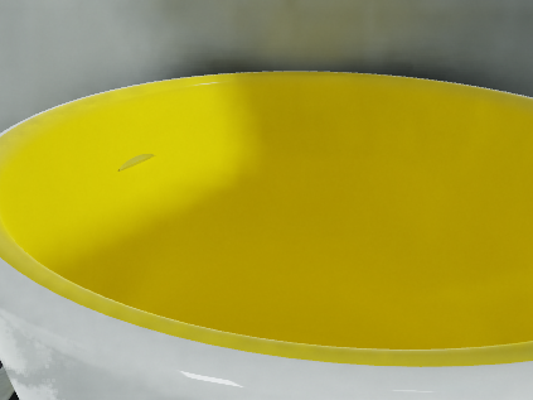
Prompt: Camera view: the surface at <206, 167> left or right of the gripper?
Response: left

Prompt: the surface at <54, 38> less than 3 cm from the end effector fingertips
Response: no

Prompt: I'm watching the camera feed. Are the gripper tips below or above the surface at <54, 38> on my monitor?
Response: below

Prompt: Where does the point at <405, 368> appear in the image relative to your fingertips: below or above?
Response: below

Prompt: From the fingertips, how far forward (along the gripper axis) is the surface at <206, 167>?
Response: 1.2 cm

